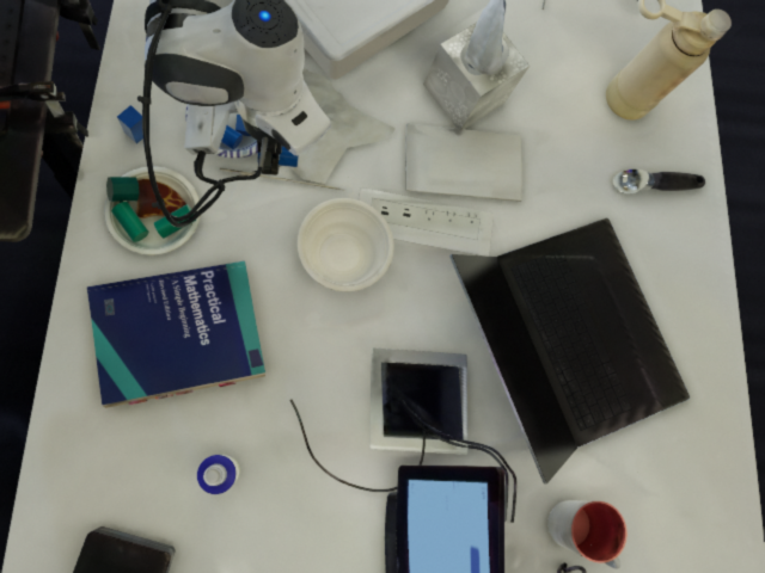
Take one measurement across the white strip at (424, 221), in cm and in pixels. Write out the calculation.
Real size ≈ 8.1 cm
Edges: (420, 244), (428, 200)
Size in the image = √((428 - 420)² + (244 - 200)²) = 45 px
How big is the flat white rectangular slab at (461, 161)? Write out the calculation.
Real size ≈ 21.2 cm
Edges: (405, 157), (522, 167)
Size in the image = √((522 - 405)² + (167 - 157)²) = 117 px
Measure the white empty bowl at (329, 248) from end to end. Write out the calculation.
Real size ≈ 15.4 cm
Edges: (297, 245), (394, 245)
Size in the image = 394 - 297 = 97 px
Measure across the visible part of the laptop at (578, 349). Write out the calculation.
Real size ≈ 34.5 cm
Edges: (534, 242), (613, 432)
Size in the image = √((613 - 534)² + (432 - 242)²) = 206 px
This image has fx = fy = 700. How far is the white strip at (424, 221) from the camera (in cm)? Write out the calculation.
Depth = focal length × real size / size in the image = 700 × 8.1 / 45 = 126.0 cm
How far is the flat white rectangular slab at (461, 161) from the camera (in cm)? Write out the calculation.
Depth = focal length × real size / size in the image = 700 × 21.2 / 117 = 126.8 cm
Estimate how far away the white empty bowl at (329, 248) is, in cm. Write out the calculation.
Depth = focal length × real size / size in the image = 700 × 15.4 / 97 = 111.1 cm
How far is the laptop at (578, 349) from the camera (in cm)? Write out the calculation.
Depth = focal length × real size / size in the image = 700 × 34.5 / 206 = 117.2 cm
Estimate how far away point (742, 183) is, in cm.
221.6
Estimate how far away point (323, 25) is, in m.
1.12
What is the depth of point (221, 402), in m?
1.08
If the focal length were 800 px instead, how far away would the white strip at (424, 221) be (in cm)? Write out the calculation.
Depth = focal length × real size / size in the image = 800 × 8.1 / 45 = 144.0 cm
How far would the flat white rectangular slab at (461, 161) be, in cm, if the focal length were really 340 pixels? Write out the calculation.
Depth = focal length × real size / size in the image = 340 × 21.2 / 117 = 61.6 cm
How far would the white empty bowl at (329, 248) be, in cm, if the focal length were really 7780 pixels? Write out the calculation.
Depth = focal length × real size / size in the image = 7780 × 15.4 / 97 = 1235.2 cm
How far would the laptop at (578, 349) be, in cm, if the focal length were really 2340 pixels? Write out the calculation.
Depth = focal length × real size / size in the image = 2340 × 34.5 / 206 = 391.9 cm
